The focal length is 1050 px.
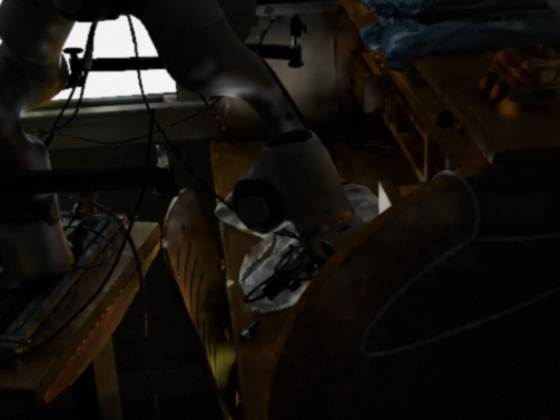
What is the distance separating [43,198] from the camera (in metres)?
1.831

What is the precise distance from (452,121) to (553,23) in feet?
1.130

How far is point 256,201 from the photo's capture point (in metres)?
1.500

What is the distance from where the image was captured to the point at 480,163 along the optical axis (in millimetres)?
1371

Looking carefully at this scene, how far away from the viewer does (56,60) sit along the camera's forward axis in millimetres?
1723

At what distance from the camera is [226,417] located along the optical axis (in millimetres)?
2002

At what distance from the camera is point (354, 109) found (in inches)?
100.50

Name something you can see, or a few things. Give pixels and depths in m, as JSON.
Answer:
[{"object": "blue cloth", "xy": [428, 6], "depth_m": 1.661}, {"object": "wooden chair", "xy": [182, 228], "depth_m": 2.130}, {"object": "toy", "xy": [523, 85], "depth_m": 1.406}]

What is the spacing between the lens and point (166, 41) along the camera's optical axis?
4.890 feet

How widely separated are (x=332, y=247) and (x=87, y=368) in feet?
2.233

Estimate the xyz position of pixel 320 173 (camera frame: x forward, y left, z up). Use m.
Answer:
(1.454, -0.056, 0.051)

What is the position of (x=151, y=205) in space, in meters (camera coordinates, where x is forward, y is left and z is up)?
(2.729, 0.325, 0.011)

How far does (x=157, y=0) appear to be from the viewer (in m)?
1.481

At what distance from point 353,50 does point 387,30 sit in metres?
0.673
